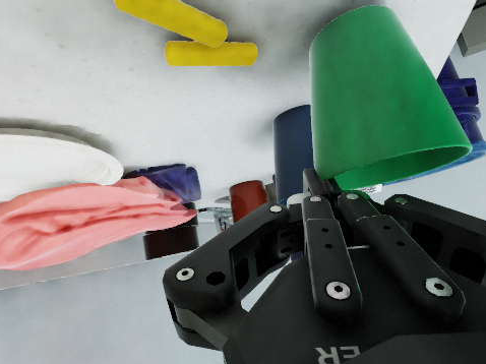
The pink cloth located at (69,211) lies ahead of the gripper tips, along the gripper axis, by 11.4cm.
Pointing the TCP at the pink cloth located at (69,211) means moving it in the image down.
Depth aside, aligning with the yellow toy fry located at (237,56) needs a move of 4.6cm to the left and 6.6cm up.
Measured at the fingertips, my distance to the white plate located at (58,154) is 22.8cm.
To bring the tool in line with the pink cloth located at (69,211), nudge it left.
Along where the gripper points, the separation between its tips and the yellow toy fry located at (237,56) is 2.8cm.
